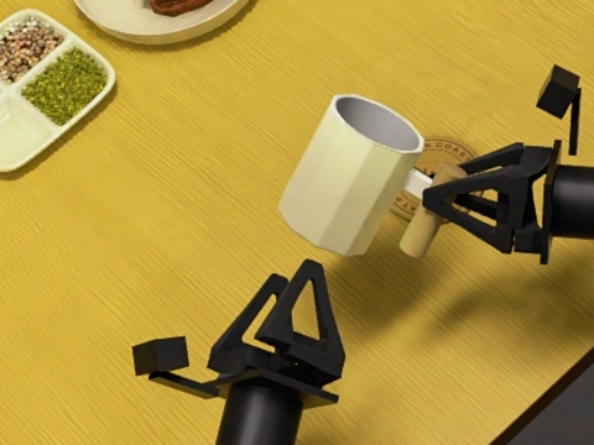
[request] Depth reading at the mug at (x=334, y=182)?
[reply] 1.22 meters, roughly.
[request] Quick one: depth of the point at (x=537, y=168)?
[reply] Around 1.20 meters.
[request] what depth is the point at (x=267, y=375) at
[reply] Maybe 1.11 meters.
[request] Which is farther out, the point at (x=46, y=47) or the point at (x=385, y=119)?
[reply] The point at (x=46, y=47), by depth.
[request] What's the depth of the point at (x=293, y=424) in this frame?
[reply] It's 1.14 meters away.
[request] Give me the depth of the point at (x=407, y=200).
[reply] It's roughly 1.43 meters from the lens.
